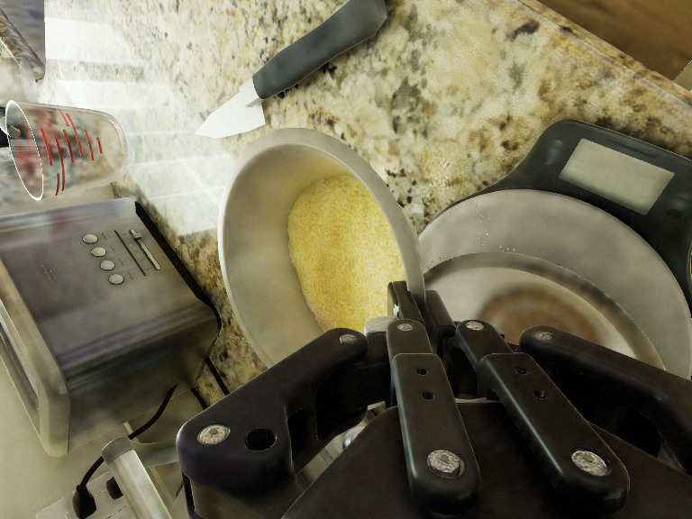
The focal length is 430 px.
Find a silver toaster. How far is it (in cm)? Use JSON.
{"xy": [110, 311], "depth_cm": 47.2}
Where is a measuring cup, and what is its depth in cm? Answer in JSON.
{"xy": [42, 164], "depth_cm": 49.7}
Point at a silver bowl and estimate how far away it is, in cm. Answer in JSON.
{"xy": [266, 261], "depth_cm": 25.2}
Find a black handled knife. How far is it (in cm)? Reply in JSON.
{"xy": [358, 22], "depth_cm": 28.3}
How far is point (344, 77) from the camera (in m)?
0.324
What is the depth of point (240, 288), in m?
0.247
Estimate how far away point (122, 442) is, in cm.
28.9
